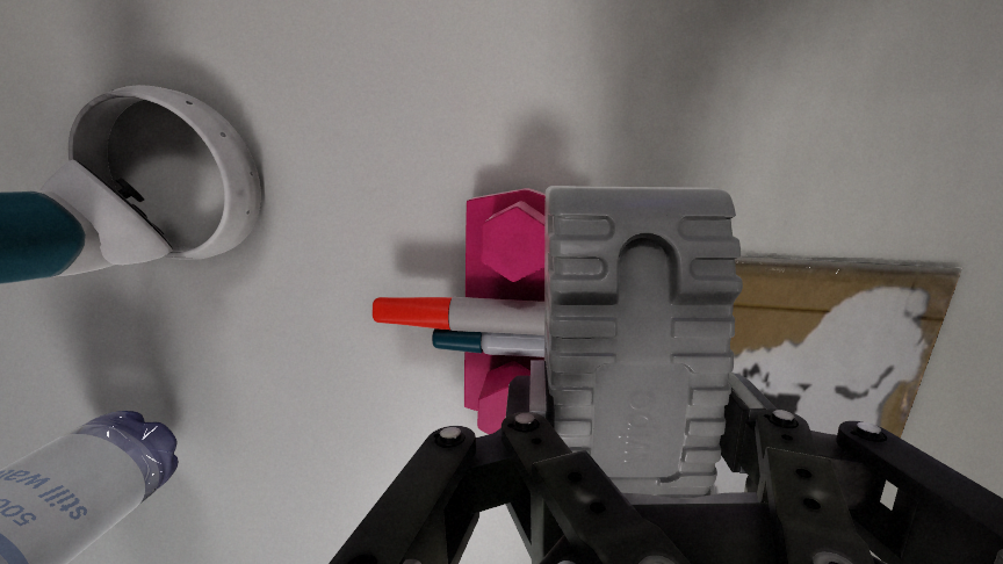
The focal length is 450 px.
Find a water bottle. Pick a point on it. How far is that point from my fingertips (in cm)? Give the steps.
Where the fingertips would meet: at (622, 379), depth ≈ 16.8 cm
Water bottle: at (72, 492), depth ≈ 24.8 cm
Ahead = object depth - fingertip depth = 24.8 - 16.8 = 8.0 cm
Right of the fingertips ≈ -29.0 cm
Down from the fingertips ≈ 7.3 cm
Straight-line distance = √(ahead² + right² + down²) = √(8.0² + (-29.0)² + 7.3²) = 31.0 cm
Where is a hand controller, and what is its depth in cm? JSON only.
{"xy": [76, 239], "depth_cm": 20.4}
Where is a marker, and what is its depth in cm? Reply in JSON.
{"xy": [519, 346], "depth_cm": 25.5}
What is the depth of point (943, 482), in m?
0.10
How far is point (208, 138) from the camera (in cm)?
23.2
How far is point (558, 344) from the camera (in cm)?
13.3
